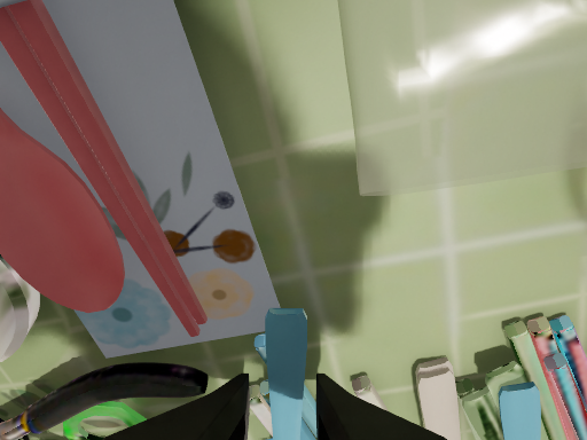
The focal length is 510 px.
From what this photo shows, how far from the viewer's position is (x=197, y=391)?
0.527 feet

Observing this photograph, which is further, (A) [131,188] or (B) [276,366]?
(B) [276,366]

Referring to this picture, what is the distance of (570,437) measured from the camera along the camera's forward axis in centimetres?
19.1

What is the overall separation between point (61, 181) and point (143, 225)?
23 mm

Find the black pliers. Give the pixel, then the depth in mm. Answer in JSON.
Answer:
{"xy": [154, 380], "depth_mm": 159}

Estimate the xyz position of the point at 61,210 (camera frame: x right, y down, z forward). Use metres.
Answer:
(-0.060, -0.003, 0.132)

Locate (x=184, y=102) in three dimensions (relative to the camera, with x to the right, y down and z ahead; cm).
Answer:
(-2.6, -2.7, 11.9)

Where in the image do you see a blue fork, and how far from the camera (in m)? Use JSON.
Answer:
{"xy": [290, 390], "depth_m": 0.169}

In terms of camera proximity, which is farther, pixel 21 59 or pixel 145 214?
pixel 145 214

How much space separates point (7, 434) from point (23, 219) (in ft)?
0.30

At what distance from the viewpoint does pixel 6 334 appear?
14.3cm

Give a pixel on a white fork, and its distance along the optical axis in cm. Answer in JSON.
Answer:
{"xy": [431, 389], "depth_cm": 17.3}

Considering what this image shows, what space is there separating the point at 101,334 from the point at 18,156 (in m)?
0.07

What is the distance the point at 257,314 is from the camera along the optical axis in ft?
0.52

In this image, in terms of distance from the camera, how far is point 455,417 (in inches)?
7.15

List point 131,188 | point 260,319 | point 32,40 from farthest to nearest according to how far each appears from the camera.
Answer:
point 260,319 > point 131,188 > point 32,40

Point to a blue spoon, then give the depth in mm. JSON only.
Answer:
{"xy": [523, 407], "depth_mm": 169}

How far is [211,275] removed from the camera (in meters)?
0.15

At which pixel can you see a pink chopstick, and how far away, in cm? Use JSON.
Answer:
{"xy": [34, 16], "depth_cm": 10.3}

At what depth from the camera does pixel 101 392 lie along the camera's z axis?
0.528ft

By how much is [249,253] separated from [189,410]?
0.04 m

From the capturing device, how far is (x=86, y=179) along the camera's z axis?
131mm
